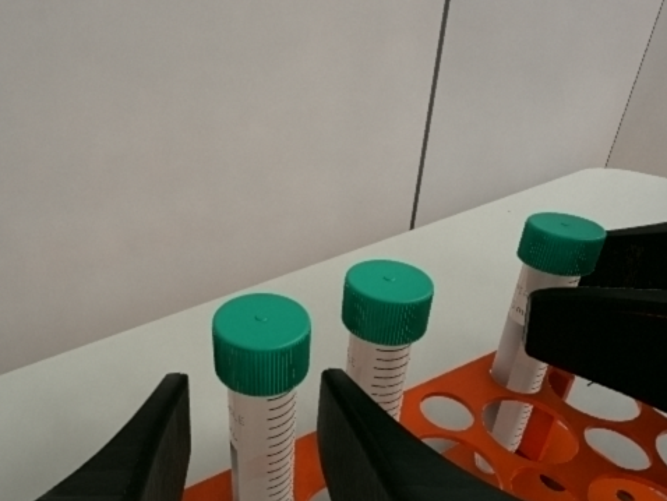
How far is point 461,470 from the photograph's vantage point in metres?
0.077

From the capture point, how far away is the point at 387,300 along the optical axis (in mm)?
111

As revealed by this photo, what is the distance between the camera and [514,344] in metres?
0.175

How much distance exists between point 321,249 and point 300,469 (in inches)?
11.02

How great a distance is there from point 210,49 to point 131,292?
168 mm

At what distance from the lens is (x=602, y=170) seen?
2.187 ft

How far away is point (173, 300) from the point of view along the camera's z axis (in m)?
0.328

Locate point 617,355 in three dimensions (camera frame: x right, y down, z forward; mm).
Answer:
(76, 29, 140)

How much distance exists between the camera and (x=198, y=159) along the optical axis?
30.0 centimetres

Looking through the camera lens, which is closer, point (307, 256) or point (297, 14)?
point (297, 14)

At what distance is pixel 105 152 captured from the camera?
10.13 inches

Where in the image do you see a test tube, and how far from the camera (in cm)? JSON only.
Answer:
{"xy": [264, 477], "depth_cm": 11.1}

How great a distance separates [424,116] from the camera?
1.415 feet

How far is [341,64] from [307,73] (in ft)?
0.102

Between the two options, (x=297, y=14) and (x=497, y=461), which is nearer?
(x=497, y=461)

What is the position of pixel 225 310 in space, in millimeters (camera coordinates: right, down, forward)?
(-25, 14, 101)

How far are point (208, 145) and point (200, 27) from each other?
71mm
